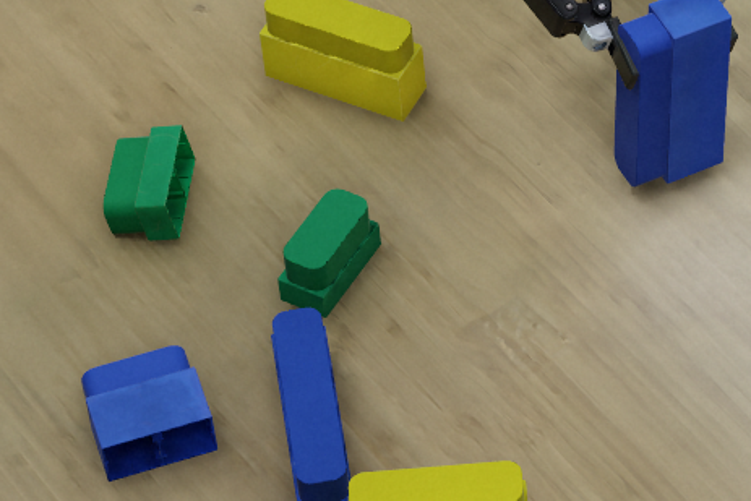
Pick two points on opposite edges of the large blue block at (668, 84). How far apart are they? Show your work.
Real span ~ 6.5 cm
Opposite edges: (616, 82), (728, 87)
Apparent span = sqrt((728 - 616)**2 + (87 - 82)**2) = 112 px
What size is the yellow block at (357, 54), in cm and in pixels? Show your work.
Real span ~ 10.0 cm
Opposite edges: (266, 24), (424, 77)
Apparent span = sqrt((424 - 266)**2 + (77 - 24)**2) = 167 px
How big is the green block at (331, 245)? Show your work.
Real span ~ 7.3 cm
Opposite edges: (289, 302), (366, 201)
Apparent span = sqrt((366 - 289)**2 + (302 - 201)**2) = 127 px
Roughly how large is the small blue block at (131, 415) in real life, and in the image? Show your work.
Real span ~ 6.4 cm
Opposite edges: (90, 427), (204, 394)
Apparent span = sqrt((204 - 90)**2 + (427 - 394)**2) = 119 px
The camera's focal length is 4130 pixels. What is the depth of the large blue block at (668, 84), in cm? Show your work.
Distance from the camera = focal length * real span / apparent span = 4130 * 6.5 / 112 = 239.7 cm
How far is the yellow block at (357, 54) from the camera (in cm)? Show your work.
Distance from the camera = focal length * real span / apparent span = 4130 * 10.0 / 167 = 247.3 cm
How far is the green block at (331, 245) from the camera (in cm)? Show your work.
Distance from the camera = focal length * real span / apparent span = 4130 * 7.3 / 127 = 237.4 cm
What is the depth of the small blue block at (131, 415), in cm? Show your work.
Distance from the camera = focal length * real span / apparent span = 4130 * 6.4 / 119 = 222.1 cm
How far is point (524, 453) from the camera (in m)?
2.310
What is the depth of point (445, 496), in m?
2.171
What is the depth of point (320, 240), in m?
2.364
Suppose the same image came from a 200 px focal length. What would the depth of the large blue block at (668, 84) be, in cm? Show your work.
Distance from the camera = focal length * real span / apparent span = 200 * 6.5 / 112 = 11.6 cm
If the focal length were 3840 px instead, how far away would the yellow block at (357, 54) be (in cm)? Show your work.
Distance from the camera = focal length * real span / apparent span = 3840 * 10.0 / 167 = 229.9 cm
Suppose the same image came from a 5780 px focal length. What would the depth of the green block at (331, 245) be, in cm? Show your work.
Distance from the camera = focal length * real span / apparent span = 5780 * 7.3 / 127 = 332.2 cm
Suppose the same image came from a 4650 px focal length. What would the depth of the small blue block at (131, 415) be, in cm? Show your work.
Distance from the camera = focal length * real span / apparent span = 4650 * 6.4 / 119 = 250.1 cm
